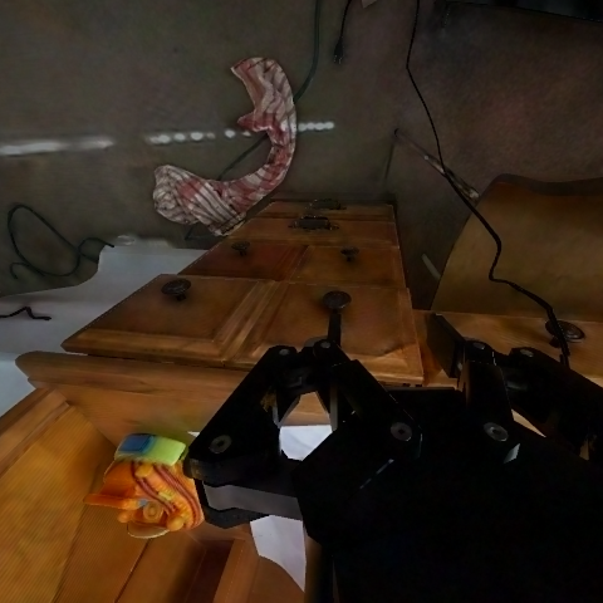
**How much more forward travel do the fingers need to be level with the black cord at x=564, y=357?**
1.8 cm

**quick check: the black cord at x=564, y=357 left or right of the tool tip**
right

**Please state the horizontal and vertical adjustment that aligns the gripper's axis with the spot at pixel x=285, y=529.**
left 9.3 cm, down 28.8 cm

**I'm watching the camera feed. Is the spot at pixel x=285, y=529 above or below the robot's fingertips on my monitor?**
below

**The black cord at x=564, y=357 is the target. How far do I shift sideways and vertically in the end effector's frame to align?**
right 14.6 cm, down 3.6 cm

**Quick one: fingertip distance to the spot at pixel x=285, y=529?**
30.5 cm

